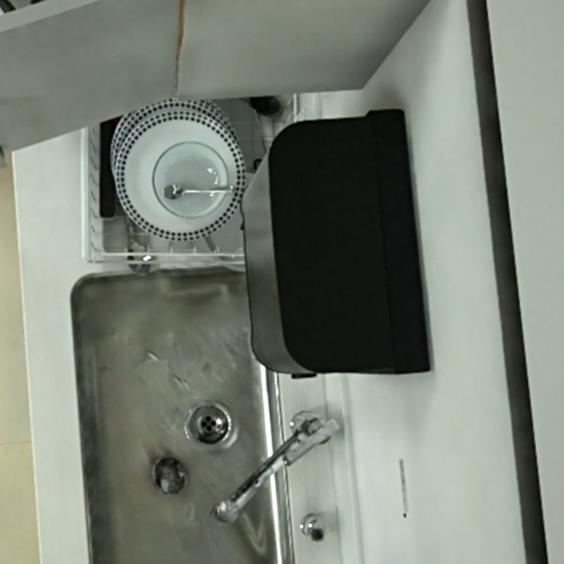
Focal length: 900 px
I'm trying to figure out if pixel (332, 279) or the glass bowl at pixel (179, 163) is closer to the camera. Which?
pixel (332, 279)
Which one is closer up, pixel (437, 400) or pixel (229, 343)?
pixel (437, 400)
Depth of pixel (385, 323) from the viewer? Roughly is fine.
4 feet
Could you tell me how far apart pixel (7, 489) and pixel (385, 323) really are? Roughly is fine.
6 feet
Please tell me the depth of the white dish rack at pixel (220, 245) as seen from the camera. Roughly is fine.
6 feet
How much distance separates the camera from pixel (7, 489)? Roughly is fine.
9 feet
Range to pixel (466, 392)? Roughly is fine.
4 feet
